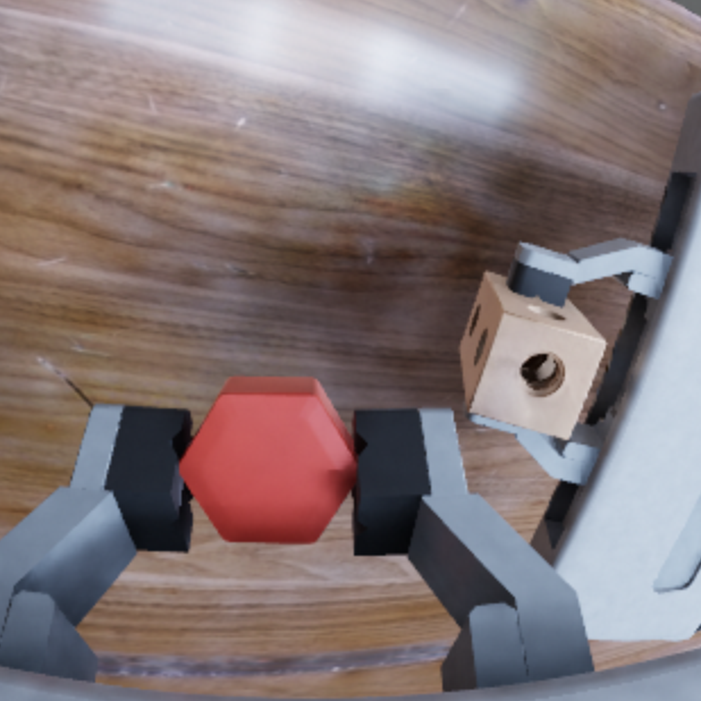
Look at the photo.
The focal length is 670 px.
Input: Check whether the wooden block located at (534, 341) lies at a greater depth than the red hexagonal block located at (286, 438). (Y/N)
Output: Y.
Input: Tell me if pixel (307, 593) is farther away than pixel (119, 357). (Y/N)
Output: Y.
Input: In this picture, how far from the camera is pixel (581, 216), in inches? Just the number.
Output: 14.3
Input: Does pixel (311, 14) lie farther from the camera than pixel (604, 604)? (Y/N)
Output: Y.
Input: Given 8 inches, is pixel (459, 384) nearer the camera than that? (Y/N)
Output: N.
